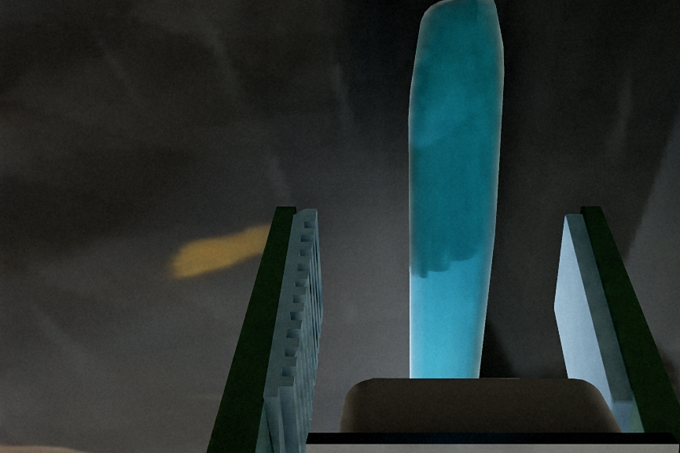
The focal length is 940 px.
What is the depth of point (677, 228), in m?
0.209
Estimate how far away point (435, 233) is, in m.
0.154
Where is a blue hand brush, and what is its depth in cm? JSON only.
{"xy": [466, 74], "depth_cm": 13.1}
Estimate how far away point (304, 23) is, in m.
0.166
